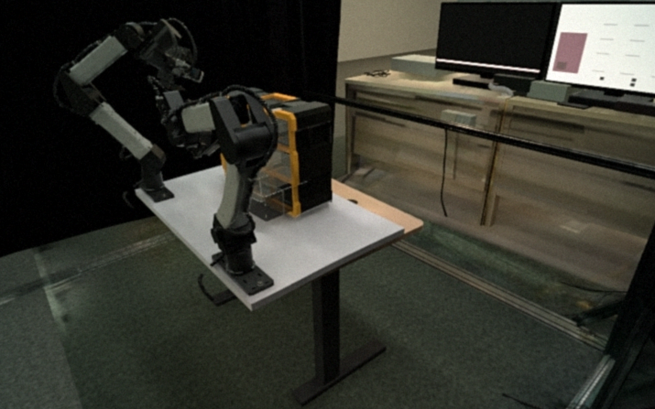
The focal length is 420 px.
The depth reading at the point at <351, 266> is 2.00 m.
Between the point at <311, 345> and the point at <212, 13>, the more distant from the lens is the point at <212, 13>.
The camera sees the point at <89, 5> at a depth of 1.95 m.
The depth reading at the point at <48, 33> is 1.90 m.
